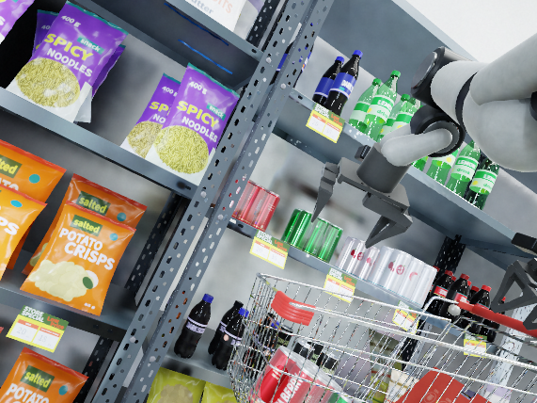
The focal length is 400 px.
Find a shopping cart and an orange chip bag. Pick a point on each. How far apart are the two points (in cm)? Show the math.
Shopping cart: at (436, 384), depth ~ 101.5 cm
Orange chip bag: at (76, 253), depth ~ 94.7 cm
Gap in the image plane ~ 95.6 cm
Depth gap = 101.5 - 94.7 = 6.8 cm
Distance = sqrt(gap in the image plane**2 + depth gap**2) = sqrt(95.6**2 + 6.8**2) = 95.8 cm
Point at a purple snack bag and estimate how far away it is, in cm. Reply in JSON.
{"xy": [55, 83], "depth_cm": 96.1}
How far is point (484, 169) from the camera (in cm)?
135.8
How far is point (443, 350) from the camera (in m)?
1.816
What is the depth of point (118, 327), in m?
0.951
